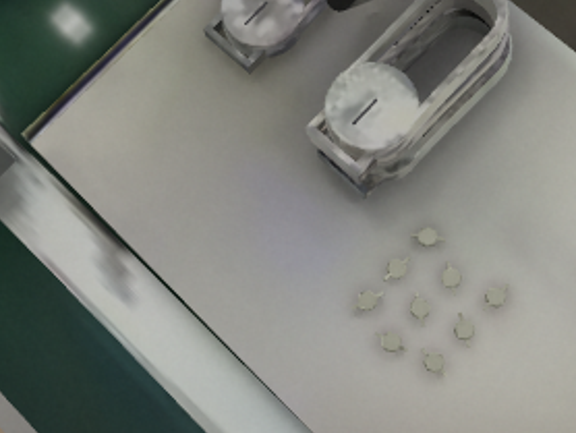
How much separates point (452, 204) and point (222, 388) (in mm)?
204

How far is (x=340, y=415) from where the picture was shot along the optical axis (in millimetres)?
801

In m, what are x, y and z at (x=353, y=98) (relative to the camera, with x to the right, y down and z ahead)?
(0.042, -0.077, 0.775)

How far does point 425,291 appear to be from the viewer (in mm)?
818

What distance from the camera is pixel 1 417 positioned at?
0.379m

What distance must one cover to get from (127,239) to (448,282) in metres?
0.226

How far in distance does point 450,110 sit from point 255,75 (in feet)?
0.472

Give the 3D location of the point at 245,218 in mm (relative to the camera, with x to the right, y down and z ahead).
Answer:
(-30, 1, 838)

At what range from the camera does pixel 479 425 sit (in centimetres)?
79.5

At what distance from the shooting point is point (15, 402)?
0.831 metres

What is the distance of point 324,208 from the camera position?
0.836 metres

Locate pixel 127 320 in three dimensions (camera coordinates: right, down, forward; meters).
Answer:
(-0.115, 0.074, 0.836)

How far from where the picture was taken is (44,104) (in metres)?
0.880

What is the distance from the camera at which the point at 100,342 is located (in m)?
0.837

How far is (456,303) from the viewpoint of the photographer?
814 mm
